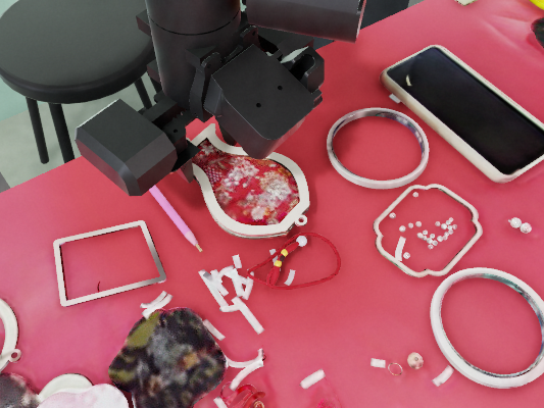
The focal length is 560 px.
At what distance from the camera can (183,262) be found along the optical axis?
440 mm

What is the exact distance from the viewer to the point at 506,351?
0.408 metres

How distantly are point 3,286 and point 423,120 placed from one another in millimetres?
392

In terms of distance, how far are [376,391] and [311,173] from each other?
0.627 feet

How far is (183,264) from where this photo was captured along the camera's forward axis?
439 mm

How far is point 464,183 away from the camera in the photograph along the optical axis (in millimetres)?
489

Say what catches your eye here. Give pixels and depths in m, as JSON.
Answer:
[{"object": "small white strip", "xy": [245, 311], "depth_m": 0.417}, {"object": "phone", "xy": [439, 85], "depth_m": 0.538}]

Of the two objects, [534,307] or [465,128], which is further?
[465,128]

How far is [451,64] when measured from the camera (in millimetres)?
554

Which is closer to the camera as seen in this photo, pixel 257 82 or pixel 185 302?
pixel 257 82

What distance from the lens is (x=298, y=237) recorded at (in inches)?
17.07

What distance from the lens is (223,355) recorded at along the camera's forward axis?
1.299ft

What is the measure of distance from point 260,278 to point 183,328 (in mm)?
71

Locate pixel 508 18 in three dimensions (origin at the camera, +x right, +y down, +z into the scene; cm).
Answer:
(25.7, -20.1, 61.2)

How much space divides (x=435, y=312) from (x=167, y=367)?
0.200 m

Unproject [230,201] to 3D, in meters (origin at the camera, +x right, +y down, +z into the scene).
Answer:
(-0.033, -0.002, 0.442)

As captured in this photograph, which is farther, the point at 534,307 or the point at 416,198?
the point at 416,198

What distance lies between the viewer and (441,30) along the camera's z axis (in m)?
0.600
